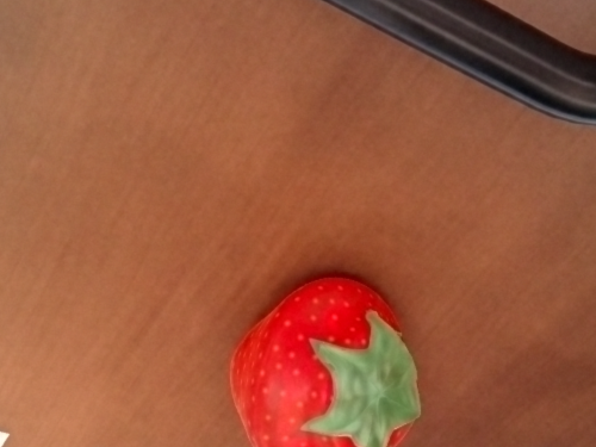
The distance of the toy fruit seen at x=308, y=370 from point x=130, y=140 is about 55 mm.
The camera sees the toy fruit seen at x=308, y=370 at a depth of 181 mm.
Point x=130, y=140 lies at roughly 179 mm from the camera.
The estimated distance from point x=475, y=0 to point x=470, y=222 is 86 mm.
